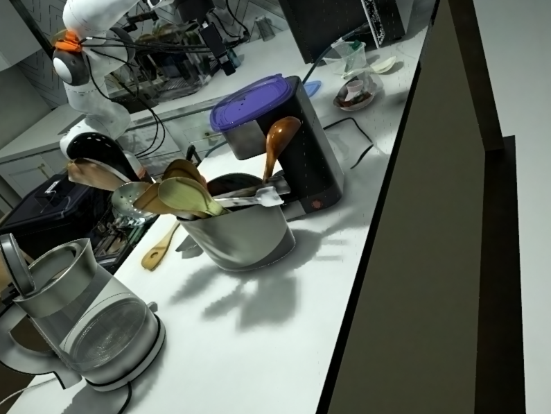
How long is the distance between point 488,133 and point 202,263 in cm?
182.9

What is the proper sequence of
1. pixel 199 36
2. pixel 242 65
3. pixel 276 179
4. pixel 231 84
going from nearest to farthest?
1. pixel 276 179
2. pixel 231 84
3. pixel 242 65
4. pixel 199 36

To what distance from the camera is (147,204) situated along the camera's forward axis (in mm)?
762

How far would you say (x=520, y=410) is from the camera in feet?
4.51

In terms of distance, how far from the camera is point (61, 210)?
5.274 feet

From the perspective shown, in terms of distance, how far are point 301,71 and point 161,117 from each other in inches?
28.33

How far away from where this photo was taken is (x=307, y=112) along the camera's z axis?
897mm

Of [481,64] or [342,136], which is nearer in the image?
[342,136]

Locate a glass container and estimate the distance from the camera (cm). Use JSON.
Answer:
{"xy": [105, 327], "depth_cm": 79.6}

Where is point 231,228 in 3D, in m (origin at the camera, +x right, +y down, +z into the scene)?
(-0.079, 0.039, 0.859)

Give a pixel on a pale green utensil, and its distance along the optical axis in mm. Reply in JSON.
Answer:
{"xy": [188, 191], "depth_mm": 760}

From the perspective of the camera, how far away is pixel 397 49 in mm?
1485

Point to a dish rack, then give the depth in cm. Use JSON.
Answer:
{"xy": [192, 75], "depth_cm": 212.2}

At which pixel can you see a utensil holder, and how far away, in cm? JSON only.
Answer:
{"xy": [247, 238], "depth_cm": 87.5}

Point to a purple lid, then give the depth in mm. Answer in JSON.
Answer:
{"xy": [252, 107], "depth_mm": 887}

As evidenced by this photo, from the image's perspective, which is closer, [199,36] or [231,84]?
[231,84]

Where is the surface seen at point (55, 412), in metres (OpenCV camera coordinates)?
(-0.385, 0.361, 0.870)

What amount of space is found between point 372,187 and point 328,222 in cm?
12.2

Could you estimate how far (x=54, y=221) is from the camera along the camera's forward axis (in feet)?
5.26

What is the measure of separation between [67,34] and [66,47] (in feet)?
0.11

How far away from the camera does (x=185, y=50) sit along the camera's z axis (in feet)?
6.60

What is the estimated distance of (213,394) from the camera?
73.9 centimetres
